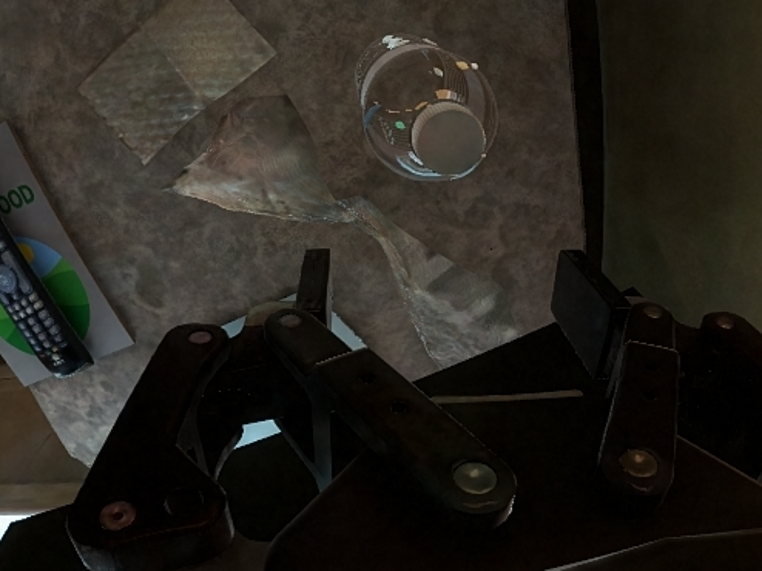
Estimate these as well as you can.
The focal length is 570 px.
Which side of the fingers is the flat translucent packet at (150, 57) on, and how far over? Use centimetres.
16.7 cm to the left.
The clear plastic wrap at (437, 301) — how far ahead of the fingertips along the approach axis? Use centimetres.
24.2 cm.
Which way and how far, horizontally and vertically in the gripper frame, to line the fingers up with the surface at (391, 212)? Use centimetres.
0.8 cm to the right; 7.9 cm down.
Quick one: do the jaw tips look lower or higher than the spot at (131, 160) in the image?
Lower.
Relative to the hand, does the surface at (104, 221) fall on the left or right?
Left.
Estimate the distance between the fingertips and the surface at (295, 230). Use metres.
0.292 m.
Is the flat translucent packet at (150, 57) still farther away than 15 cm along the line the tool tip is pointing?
Yes.
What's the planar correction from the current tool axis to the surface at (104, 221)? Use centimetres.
22.9 cm to the left; 8.0 cm down.
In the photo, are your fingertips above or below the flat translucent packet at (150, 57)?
Below.
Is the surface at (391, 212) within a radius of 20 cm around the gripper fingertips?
No.
